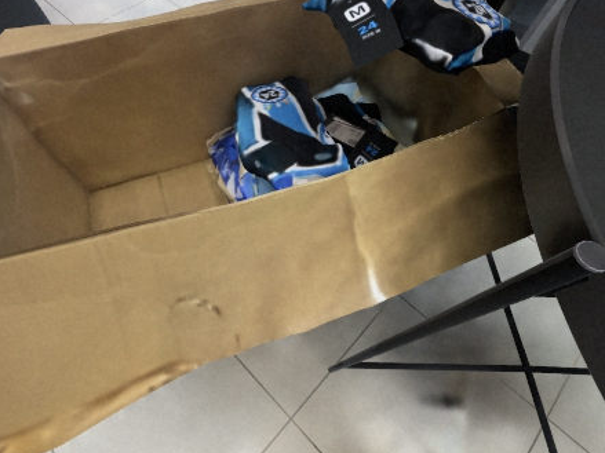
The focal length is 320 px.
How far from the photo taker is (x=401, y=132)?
0.61 metres

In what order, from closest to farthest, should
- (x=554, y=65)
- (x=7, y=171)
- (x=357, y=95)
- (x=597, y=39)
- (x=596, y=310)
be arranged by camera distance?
(x=596, y=310) < (x=554, y=65) < (x=597, y=39) < (x=7, y=171) < (x=357, y=95)

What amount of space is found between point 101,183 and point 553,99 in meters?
0.72

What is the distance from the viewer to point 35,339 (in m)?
0.27

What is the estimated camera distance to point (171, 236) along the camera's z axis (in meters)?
0.30

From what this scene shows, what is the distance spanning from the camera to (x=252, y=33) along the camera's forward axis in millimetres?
513

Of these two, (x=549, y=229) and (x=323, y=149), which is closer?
(x=549, y=229)

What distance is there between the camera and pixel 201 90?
0.57m

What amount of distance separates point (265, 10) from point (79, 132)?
1.228 feet

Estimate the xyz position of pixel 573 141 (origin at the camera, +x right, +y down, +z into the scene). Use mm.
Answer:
(168, -53, 216)

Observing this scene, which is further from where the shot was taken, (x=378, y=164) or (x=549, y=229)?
(x=378, y=164)

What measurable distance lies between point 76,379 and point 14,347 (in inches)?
2.42

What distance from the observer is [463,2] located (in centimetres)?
34.9

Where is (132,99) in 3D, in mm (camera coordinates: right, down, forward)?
(-293, -218, 524)

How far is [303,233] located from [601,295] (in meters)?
0.21

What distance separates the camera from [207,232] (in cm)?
30.3

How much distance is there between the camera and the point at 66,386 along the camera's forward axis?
0.885ft

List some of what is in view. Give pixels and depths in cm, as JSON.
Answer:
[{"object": "open brown cardboard box", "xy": [48, 216], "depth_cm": 46.4}, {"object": "folded jersey", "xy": [445, 41], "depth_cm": 33.6}]
